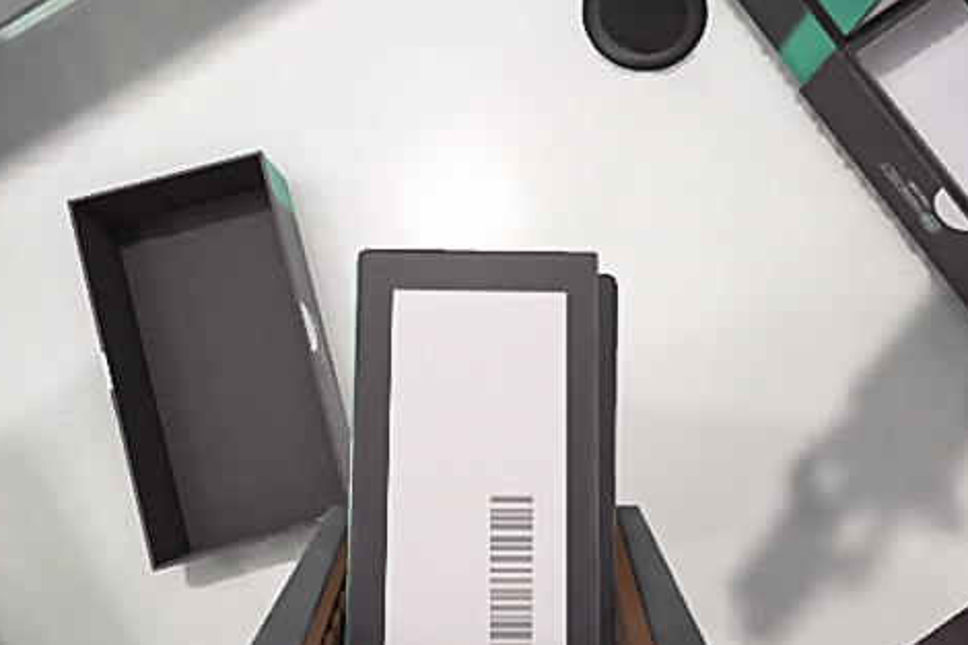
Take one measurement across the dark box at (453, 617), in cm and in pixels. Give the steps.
True size ≈ 3.7 cm
Edges: (346, 617), (599, 617)
Apparent size = 599 − 346 = 253 px
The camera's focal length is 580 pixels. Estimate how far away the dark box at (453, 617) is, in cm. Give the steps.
Depth = focal length × true size / apparent size = 580 × 3.7 / 253 = 8.5 cm
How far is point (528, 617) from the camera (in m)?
0.085
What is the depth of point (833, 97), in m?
0.331
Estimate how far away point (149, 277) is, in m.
0.340
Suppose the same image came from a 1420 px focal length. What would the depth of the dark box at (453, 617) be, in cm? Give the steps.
Depth = focal length × true size / apparent size = 1420 × 3.7 / 253 = 20.8 cm
